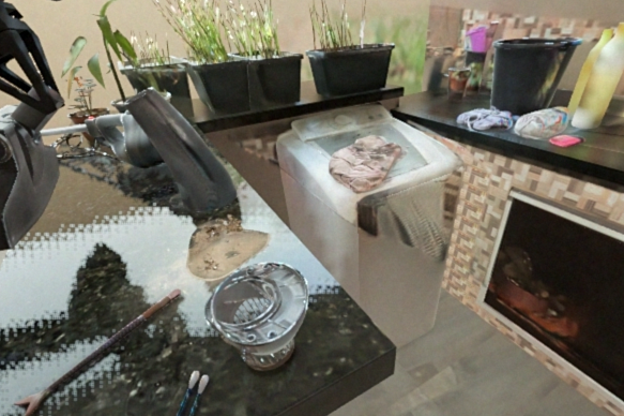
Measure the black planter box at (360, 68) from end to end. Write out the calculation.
Real size ≈ 31.8 cm
Opposite edges: (312, 74), (389, 65)
Size in pixels = √((389 − 312)² + (74 − 65)²) = 78 px
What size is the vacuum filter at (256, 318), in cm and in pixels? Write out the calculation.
Real size ≈ 8.5 cm
Opposite edges: (230, 345), (301, 274)
Size in pixels = √((301 − 230)² + (345 − 274)²) = 100 px
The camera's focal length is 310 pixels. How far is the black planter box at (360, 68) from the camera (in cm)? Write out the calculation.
Depth = focal length × real size / size in pixels = 310 × 31.8 / 78 = 126.4 cm
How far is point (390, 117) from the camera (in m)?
1.263
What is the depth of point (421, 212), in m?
1.007
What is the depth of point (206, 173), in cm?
48.5
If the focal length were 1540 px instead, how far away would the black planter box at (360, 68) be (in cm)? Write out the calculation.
Depth = focal length × real size / size in pixels = 1540 × 31.8 / 78 = 627.8 cm
